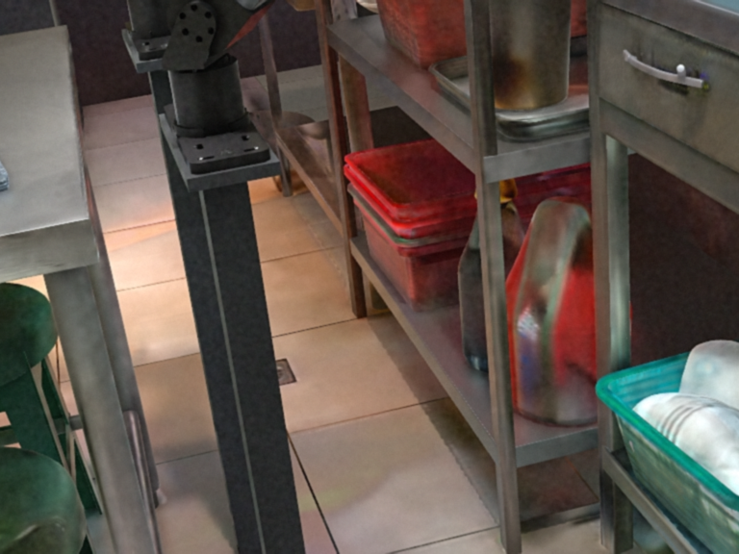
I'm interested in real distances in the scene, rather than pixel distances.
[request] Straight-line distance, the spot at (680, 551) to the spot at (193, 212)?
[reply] 2.5 ft
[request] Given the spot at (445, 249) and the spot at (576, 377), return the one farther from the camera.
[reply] the spot at (445, 249)
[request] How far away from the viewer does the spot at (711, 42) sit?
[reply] 3.7 ft
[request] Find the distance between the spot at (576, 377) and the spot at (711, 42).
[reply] 2.1 ft
